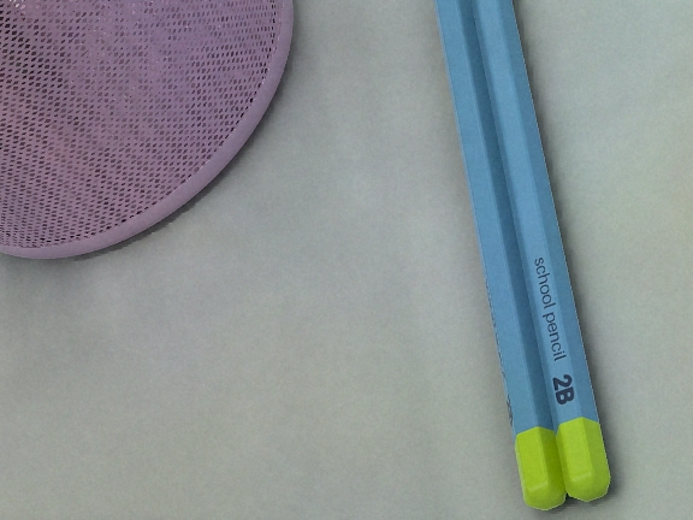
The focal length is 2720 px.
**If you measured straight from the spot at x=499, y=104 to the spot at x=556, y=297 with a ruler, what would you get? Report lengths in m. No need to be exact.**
0.04

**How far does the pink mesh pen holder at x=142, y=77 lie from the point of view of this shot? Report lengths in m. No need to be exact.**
0.48

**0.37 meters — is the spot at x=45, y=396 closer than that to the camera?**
No.

